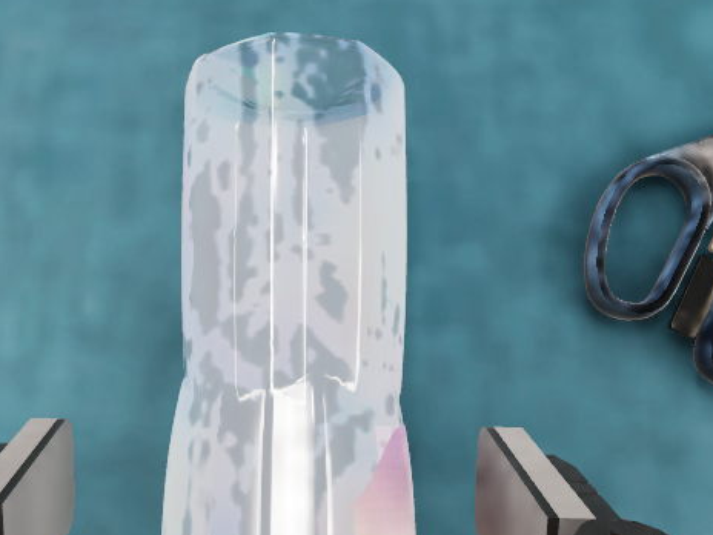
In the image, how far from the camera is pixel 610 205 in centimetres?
21.5

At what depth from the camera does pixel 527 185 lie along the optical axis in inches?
8.85

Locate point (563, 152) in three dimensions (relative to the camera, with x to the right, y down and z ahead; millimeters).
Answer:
(55, -32, 228)

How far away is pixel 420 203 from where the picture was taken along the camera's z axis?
0.221 meters

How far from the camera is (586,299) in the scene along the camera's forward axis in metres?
0.220

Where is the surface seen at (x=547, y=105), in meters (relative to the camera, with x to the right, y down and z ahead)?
(0.052, -0.046, 0.230)

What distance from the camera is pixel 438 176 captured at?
0.223m

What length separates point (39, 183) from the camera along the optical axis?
8.31 inches

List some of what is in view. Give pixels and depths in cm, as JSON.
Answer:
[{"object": "clear plastic bottle", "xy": [318, 458], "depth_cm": 15.1}]

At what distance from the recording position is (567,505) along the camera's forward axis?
0.118 meters

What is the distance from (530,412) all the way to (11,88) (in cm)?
16.9

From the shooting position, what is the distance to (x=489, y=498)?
0.470ft
